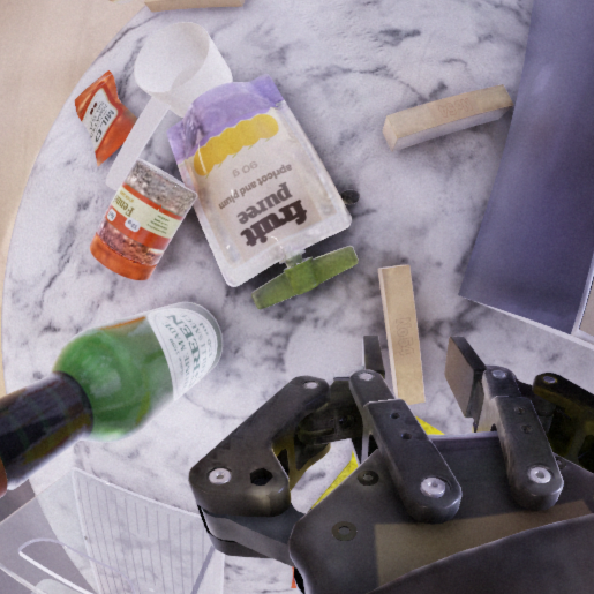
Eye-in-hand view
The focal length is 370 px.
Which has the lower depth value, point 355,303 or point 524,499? point 524,499
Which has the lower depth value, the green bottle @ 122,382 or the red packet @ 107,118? the green bottle
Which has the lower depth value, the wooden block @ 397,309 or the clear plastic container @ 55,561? the wooden block
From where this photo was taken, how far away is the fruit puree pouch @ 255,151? ~18.7 cm
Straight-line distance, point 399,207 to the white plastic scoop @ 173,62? ~17.4 cm
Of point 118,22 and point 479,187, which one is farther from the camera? point 118,22
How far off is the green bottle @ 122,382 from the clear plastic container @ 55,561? ~25.6 cm
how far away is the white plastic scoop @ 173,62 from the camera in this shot ~20.0 cm
